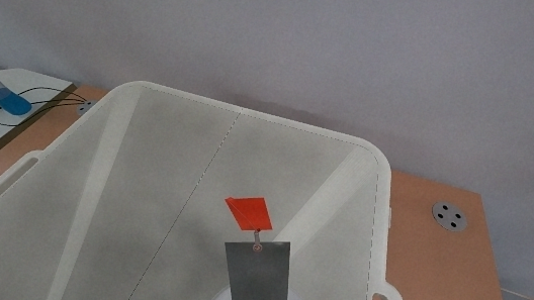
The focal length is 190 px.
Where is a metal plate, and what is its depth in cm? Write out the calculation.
Location: (250, 268)
Opposite edges: (229, 279), (288, 279)
Apparent span = 288 - 229 = 59 px
Actual span ≈ 4.3 cm
Depth = focal length × actual span / apparent span = 190 × 4.3 / 59 = 13.8 cm
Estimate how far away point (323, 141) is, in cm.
32.2
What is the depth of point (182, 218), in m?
0.26
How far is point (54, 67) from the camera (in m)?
0.76
